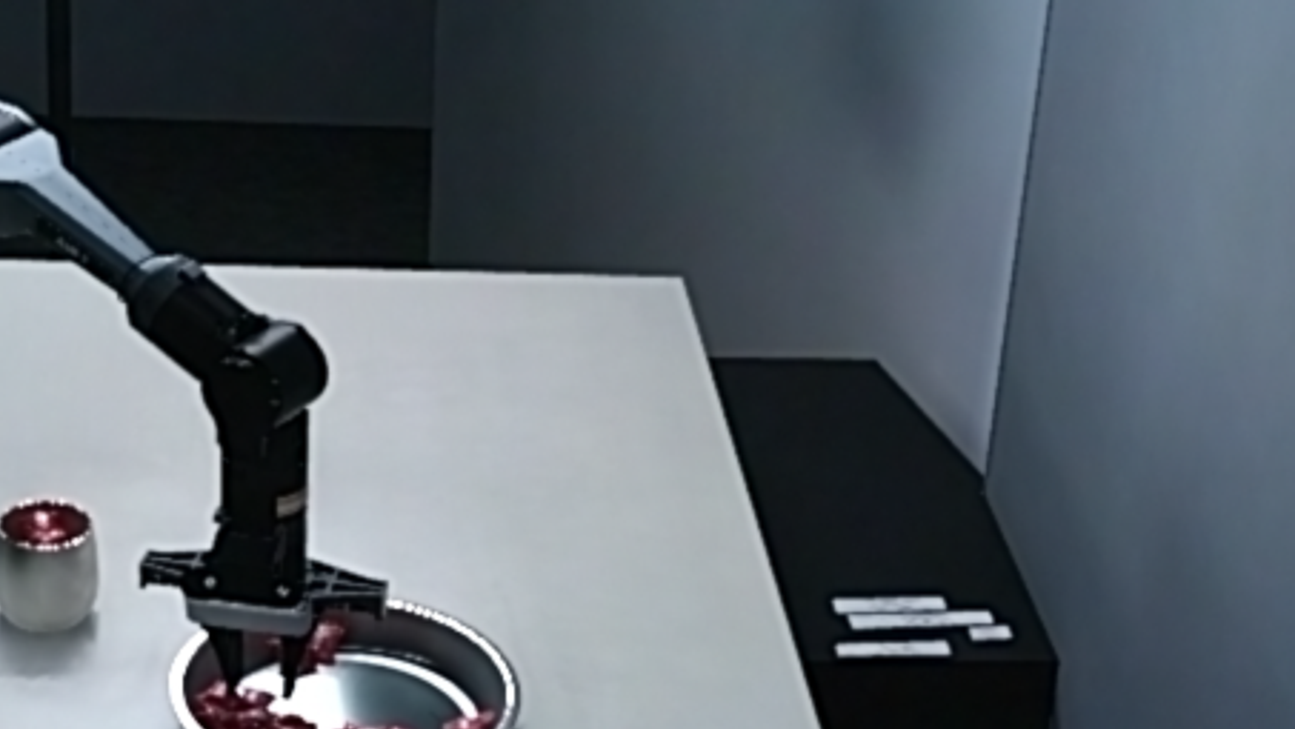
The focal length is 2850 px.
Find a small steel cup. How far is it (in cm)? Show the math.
Location: (38, 584)
Endpoints: (45, 500), (45, 631)
Span in pixels = 631 - 500 = 131 px
True span ≈ 9.5 cm
Depth = focal length × true span / span in pixels = 2850 × 9.5 / 131 = 206.7 cm
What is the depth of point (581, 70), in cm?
357.1
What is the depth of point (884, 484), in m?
2.63
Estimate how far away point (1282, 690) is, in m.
1.87
